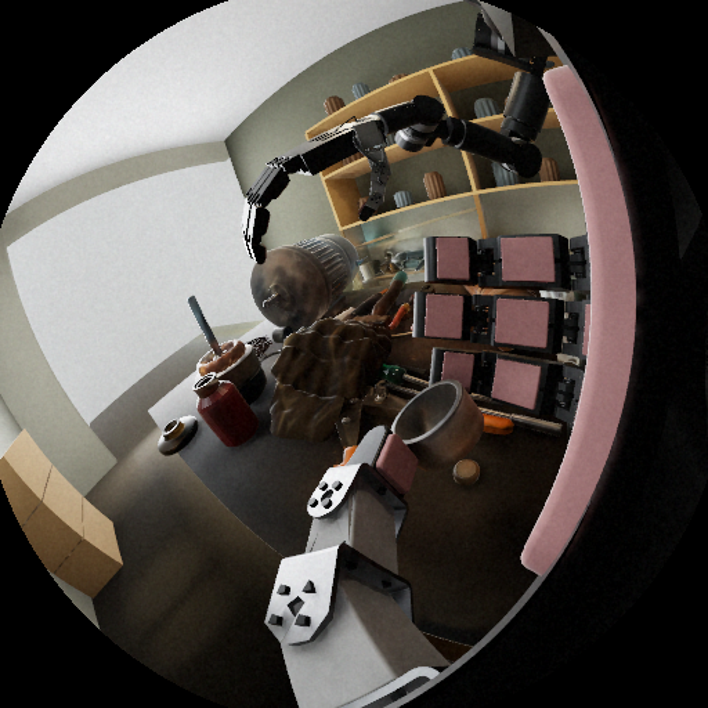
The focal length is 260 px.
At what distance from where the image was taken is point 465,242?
122 mm

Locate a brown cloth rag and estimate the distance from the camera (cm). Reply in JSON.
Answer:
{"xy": [324, 379], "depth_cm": 31.9}

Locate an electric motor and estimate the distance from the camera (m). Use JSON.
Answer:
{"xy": [280, 288], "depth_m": 0.507}

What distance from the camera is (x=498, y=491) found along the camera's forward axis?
0.158 m

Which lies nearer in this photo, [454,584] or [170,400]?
[454,584]

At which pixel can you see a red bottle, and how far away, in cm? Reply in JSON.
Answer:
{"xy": [224, 416], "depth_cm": 28.3}

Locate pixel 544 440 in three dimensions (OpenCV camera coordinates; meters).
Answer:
(0.166, 0.076, 0.175)

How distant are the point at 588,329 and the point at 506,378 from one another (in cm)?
5.5

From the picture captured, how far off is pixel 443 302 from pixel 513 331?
42 millimetres

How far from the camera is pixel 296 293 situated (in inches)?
20.20

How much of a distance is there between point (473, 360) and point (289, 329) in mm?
489

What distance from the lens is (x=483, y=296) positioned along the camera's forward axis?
0.432 feet

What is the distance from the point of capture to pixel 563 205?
44.57 inches

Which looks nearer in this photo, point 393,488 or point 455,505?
point 393,488

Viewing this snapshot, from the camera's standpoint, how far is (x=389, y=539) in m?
0.078

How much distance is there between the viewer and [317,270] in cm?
49.3

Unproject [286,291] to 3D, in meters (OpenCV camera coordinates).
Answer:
(-0.138, -0.129, 0.509)

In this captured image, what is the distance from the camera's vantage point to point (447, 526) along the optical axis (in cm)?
15.1

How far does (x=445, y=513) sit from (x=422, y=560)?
4.1 cm

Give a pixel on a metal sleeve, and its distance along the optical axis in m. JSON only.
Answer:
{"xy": [440, 439], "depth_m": 0.111}

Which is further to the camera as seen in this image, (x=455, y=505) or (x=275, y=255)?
(x=275, y=255)
